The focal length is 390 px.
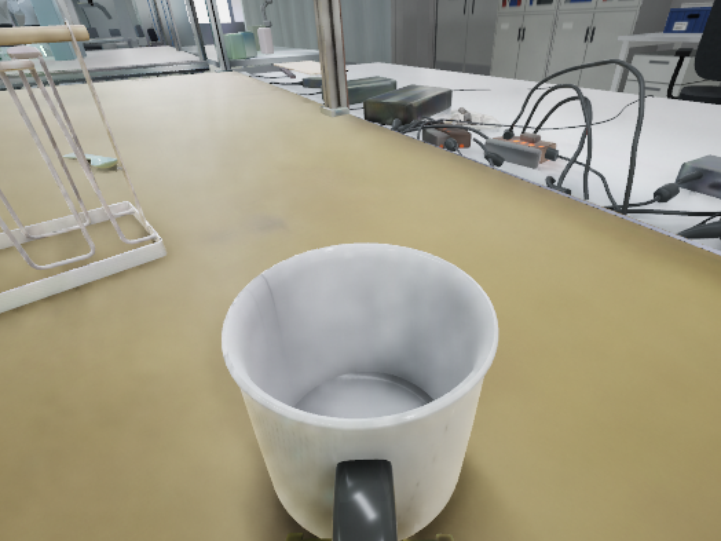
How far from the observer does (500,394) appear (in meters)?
0.209

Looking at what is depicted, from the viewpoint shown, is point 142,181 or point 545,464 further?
point 142,181

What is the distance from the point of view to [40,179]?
573 mm

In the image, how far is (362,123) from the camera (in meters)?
0.785

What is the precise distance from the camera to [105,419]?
212mm

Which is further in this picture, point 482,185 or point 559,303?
point 482,185

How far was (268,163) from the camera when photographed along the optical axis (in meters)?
0.587

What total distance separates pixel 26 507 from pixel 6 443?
4.6 cm

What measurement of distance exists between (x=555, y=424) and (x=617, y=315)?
11.0cm

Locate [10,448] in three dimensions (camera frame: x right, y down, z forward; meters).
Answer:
(-0.174, 0.089, 0.201)

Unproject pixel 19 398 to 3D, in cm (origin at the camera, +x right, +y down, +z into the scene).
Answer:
(-19.2, 7.3, 22.8)

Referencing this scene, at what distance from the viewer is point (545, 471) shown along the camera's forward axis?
17.2 cm

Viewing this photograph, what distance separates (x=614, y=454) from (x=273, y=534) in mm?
155

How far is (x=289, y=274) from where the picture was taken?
0.545 feet

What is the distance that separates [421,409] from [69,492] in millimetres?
177

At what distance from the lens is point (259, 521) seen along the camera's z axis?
16.3 cm

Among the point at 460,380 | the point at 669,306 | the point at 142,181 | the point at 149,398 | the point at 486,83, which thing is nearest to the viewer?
the point at 460,380
